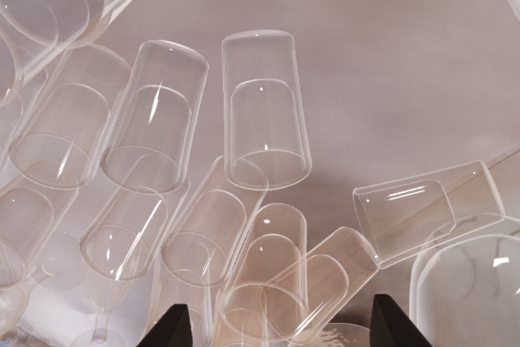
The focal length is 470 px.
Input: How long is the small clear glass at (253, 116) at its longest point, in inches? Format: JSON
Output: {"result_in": 2}
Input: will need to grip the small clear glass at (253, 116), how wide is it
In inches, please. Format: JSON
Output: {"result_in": 1}
